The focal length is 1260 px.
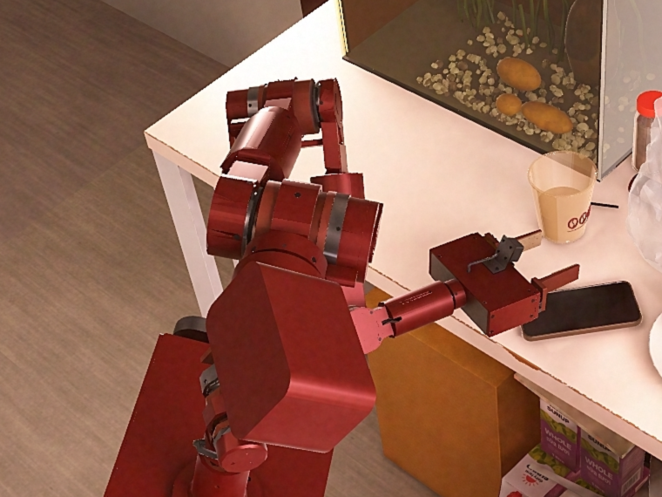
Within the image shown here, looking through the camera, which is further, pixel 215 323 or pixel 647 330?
pixel 647 330

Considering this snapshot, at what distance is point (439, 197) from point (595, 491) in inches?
22.54

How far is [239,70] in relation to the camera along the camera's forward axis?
212.6cm

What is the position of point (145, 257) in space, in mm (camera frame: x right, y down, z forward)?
(-449, 22, 3033)

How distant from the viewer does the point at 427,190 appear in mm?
1856

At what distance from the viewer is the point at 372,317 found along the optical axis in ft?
5.055

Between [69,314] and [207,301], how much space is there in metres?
0.751

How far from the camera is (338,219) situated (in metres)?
1.236

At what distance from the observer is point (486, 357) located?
2.083 metres

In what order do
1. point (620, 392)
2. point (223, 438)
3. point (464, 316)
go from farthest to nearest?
point (464, 316)
point (620, 392)
point (223, 438)

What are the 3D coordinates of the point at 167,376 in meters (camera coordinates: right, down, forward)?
(-0.133, 0.104, 1.017)

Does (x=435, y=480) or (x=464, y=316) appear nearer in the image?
(x=464, y=316)

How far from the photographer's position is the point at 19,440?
268.1 cm

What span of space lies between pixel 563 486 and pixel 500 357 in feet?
1.726

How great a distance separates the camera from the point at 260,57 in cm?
214.3

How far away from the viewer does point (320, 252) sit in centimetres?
122.5

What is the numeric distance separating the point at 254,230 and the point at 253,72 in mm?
880
